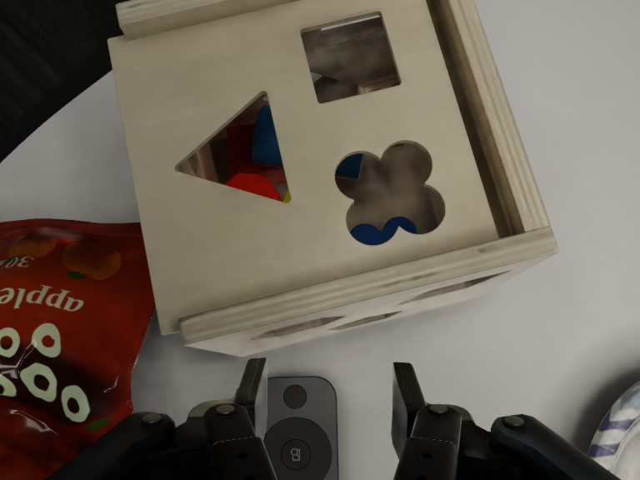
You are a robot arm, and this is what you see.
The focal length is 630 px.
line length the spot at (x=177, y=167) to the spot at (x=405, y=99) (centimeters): 10
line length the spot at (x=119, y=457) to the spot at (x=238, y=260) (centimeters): 11
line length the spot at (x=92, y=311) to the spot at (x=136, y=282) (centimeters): 3
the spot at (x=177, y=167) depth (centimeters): 25
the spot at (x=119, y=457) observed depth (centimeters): 14
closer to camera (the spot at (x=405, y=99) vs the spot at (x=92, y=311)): spot at (x=405, y=99)
